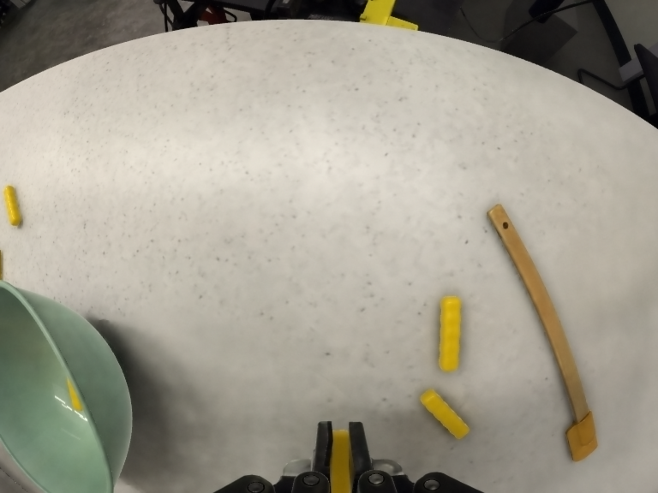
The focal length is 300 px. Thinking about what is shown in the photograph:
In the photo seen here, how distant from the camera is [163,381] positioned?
0.18 m

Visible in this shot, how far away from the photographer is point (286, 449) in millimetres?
182

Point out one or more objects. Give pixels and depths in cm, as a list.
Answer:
- utensil (581,430): 17.1 cm

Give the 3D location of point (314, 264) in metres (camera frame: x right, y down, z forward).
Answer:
(-0.009, 0.011, 0.187)

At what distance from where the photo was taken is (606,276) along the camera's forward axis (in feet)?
0.61

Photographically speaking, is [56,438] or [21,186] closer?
[56,438]

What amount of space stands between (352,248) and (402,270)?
0.03 m

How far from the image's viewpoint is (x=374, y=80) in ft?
0.63

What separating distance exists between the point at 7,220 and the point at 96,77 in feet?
0.60

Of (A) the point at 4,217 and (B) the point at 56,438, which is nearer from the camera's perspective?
(B) the point at 56,438

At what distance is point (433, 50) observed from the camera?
0.630ft

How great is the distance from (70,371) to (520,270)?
274mm

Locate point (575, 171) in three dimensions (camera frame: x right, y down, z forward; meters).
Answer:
(0.208, -0.063, 0.188)

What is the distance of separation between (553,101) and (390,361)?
257 mm

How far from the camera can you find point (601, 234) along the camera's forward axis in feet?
0.61

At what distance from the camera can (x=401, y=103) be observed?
190mm

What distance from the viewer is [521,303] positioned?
185 mm
